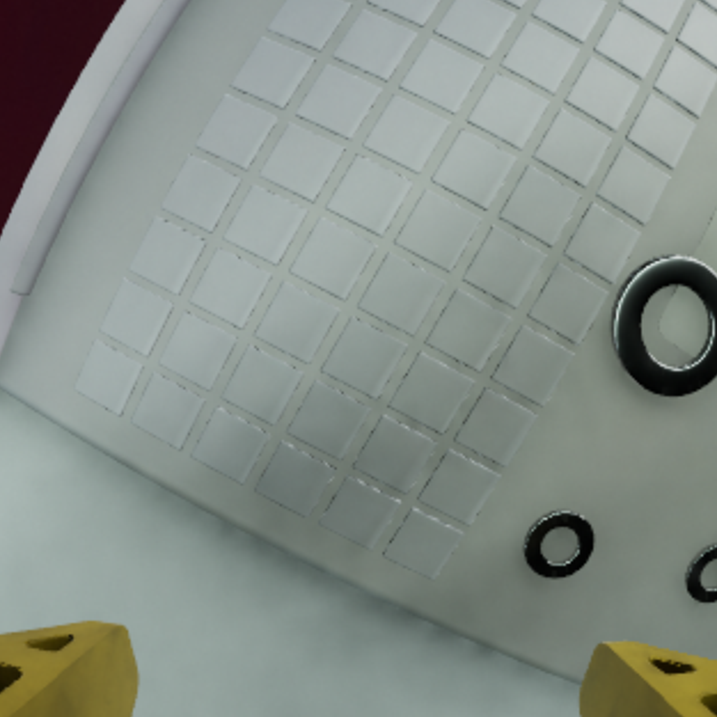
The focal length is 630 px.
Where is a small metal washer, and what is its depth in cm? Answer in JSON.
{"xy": [569, 516], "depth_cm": 15.5}
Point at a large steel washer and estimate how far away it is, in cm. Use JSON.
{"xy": [683, 379], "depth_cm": 14.8}
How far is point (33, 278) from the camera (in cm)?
14.9
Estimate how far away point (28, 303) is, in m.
0.15
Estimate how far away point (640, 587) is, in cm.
15.9
